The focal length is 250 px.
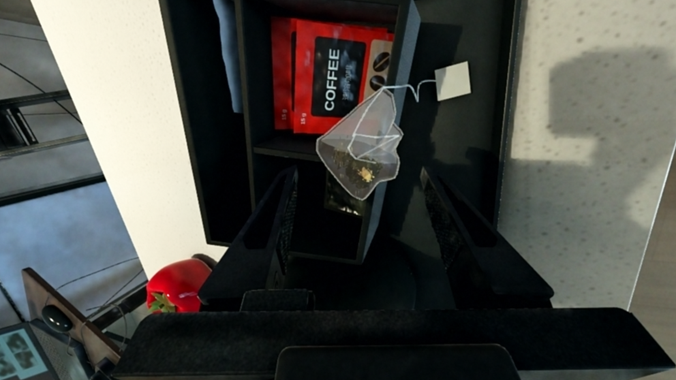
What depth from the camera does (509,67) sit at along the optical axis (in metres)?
0.147

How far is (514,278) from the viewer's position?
6.9 cm

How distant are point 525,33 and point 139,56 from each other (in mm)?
360

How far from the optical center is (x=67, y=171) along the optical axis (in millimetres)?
1190

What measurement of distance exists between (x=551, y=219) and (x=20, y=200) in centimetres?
167.0

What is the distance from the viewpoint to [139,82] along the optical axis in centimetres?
28.6

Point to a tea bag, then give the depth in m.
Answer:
(344,154), 0.121 m

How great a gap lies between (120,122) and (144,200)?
0.108 meters

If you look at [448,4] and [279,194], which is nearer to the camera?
[279,194]

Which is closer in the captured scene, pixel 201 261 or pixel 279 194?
pixel 279 194

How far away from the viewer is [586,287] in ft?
0.614

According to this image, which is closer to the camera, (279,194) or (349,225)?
(279,194)

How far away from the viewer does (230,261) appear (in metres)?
0.073

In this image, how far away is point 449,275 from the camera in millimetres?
94

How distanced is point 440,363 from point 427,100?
0.587 ft

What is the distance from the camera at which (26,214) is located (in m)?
1.031

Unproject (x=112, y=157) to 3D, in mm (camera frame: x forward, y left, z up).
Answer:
(351, 315, 44)

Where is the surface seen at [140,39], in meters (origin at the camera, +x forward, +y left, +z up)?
(0.266, 0.209, 0.160)

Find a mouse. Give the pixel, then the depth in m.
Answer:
(57,316), 0.772 m
